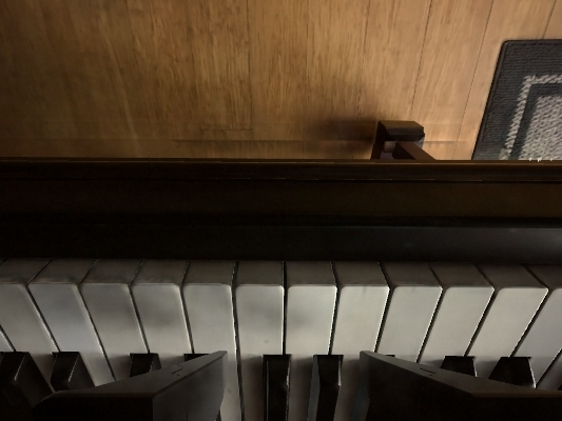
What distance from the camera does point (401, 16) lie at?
0.749 m

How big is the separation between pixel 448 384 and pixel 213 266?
0.107 m

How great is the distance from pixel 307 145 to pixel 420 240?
75.6 cm

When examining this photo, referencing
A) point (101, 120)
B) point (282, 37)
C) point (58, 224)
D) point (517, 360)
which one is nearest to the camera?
point (58, 224)

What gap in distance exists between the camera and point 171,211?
153 millimetres

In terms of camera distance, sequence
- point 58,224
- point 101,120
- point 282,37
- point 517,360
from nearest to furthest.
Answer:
point 58,224 → point 517,360 → point 282,37 → point 101,120

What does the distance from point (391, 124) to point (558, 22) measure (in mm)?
443

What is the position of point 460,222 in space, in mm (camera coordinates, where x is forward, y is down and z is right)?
(151, 6, 82)

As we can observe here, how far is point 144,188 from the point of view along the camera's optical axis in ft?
0.573

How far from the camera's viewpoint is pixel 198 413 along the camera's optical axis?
0.103 metres

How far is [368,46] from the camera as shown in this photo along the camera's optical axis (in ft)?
2.549

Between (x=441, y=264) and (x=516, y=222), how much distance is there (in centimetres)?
3.7

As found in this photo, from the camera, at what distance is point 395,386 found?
110mm

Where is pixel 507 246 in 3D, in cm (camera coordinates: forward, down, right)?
(15.7, 1.7, 10.8)

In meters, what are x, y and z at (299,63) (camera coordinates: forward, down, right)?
(0.792, -0.358, 0.046)

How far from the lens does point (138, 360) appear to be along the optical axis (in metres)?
0.167

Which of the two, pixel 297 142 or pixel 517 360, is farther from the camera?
pixel 297 142

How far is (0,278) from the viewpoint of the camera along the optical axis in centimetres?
14.9

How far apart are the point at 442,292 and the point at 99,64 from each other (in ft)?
2.990

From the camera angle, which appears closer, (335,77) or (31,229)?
(31,229)

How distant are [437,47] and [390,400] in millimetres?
871

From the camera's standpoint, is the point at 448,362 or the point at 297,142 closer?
the point at 448,362

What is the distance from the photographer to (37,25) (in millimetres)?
746
